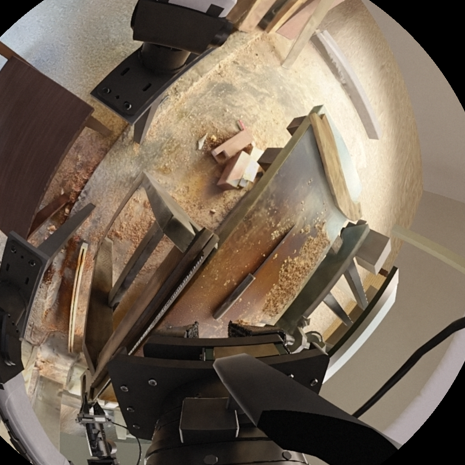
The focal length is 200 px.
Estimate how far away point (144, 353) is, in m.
0.084
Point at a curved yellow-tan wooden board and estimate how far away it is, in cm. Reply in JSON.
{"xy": [343, 198], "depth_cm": 42.0}
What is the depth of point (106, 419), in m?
0.345
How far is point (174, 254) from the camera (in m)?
0.333
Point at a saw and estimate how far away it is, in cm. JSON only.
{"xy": [143, 334], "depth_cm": 31.8}
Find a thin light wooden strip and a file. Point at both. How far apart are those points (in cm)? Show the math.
Thin light wooden strip: at (74, 304), depth ≈ 106.8 cm
File: at (230, 300), depth ≈ 37.6 cm
Gap in the image plane ≈ 99.4 cm
Depth gap = 106.8 - 37.6 = 69.2 cm
Distance = √(gap in the image plane² + depth gap²) = √(99.4² + 69.2²) = 121.1 cm
